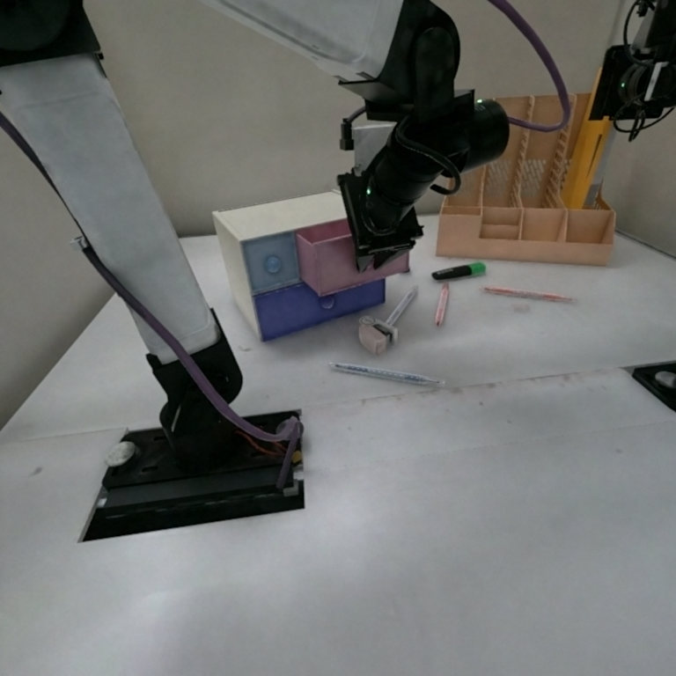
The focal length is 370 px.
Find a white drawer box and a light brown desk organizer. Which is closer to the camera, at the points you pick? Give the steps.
White drawer box: at (319, 282), depth ~ 49.7 cm
Light brown desk organizer: at (473, 224), depth ~ 74.9 cm
Depths: 49.7 < 74.9
Answer: white drawer box
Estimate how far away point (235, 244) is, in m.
0.509
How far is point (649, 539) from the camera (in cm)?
30.1
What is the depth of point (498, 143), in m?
0.343
